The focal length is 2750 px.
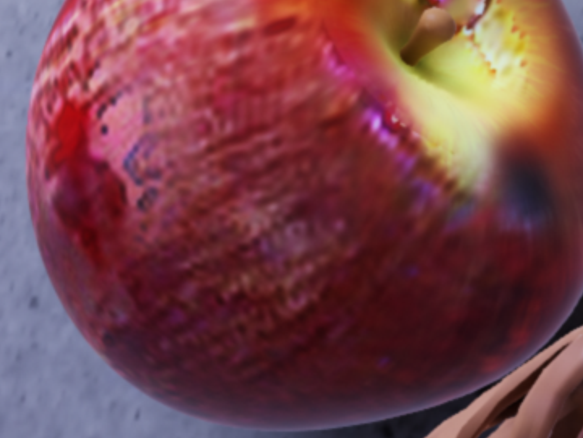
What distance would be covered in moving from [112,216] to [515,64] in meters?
0.056

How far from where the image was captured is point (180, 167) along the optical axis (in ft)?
1.070

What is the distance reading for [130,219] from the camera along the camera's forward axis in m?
0.332

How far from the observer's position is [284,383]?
0.339 meters

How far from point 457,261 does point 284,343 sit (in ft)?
0.076

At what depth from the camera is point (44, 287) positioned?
423mm

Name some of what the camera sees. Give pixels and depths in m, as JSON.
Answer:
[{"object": "red apple", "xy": [431, 176], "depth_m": 0.327}]

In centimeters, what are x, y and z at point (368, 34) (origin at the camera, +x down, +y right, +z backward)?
(-2.2, 0.9, -33.4)

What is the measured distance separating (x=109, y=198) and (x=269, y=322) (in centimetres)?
2.5

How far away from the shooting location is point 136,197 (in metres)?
0.330

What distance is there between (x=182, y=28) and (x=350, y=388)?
0.161 feet

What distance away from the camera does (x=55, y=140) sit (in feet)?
1.122

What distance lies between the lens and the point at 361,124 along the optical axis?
1.066 feet

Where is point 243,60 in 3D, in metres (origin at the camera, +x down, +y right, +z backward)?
(-0.019, -0.006, -0.325)

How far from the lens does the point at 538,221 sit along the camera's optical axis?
0.338m
